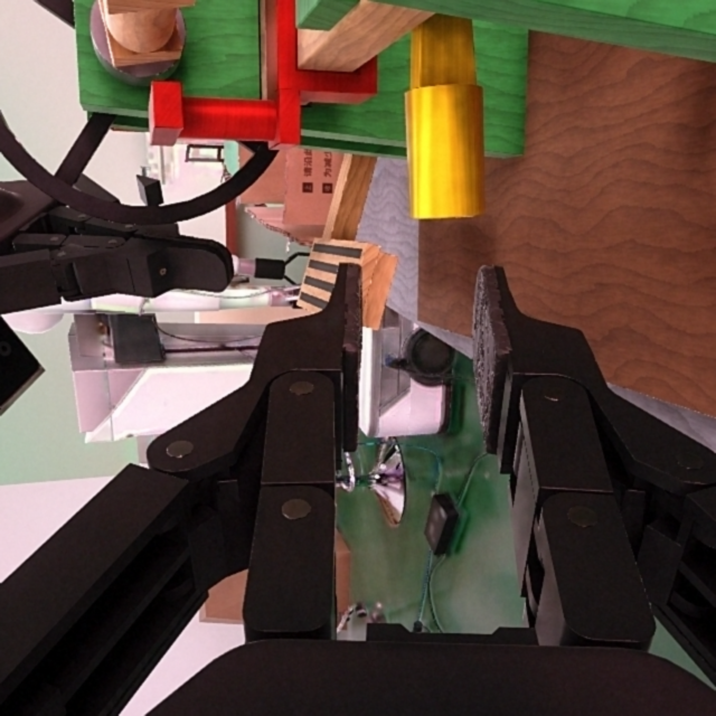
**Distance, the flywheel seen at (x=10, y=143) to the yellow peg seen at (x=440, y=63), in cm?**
Looks like 16.8 cm.

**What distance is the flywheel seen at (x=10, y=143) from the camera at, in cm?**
It's roughly 26.4 cm from the lens.

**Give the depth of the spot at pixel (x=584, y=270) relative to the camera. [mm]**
255 mm from the camera.

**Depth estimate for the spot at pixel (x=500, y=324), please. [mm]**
Estimated at 136 mm.

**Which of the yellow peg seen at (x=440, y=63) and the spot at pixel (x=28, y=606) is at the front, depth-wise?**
The closer one is the spot at pixel (x=28, y=606).

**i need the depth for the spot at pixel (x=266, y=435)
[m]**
Roughly 0.109 m.

